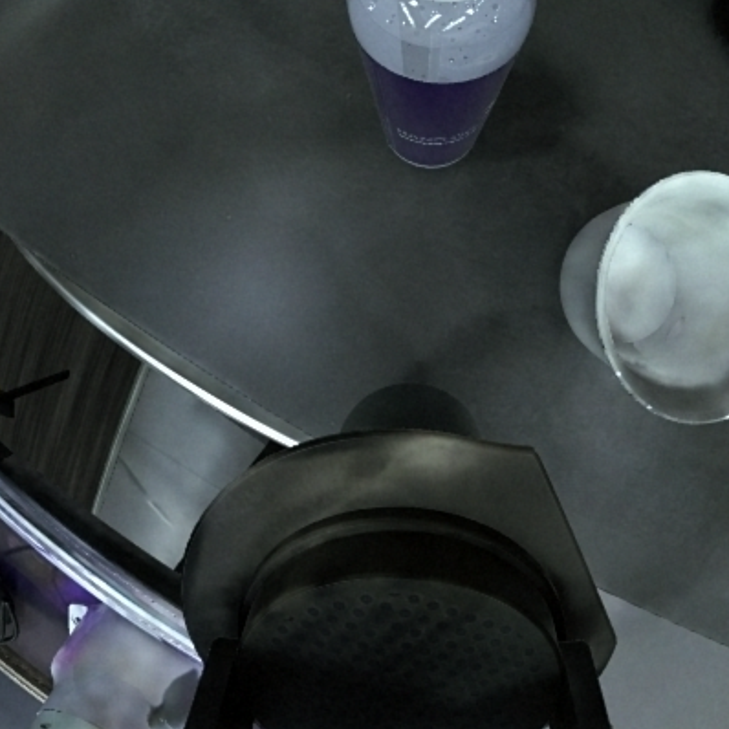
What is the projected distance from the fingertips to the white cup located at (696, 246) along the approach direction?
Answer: The approach-axis offset between the TCP and the white cup located at (696, 246) is 15.2 cm.
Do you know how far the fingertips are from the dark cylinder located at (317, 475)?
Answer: The separation between the fingertips and the dark cylinder located at (317, 475) measures 4.7 cm.
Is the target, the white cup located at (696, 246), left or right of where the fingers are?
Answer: To grasp the white cup located at (696, 246), the jaws have to slide right.
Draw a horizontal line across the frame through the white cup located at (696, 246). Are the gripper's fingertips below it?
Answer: Yes.
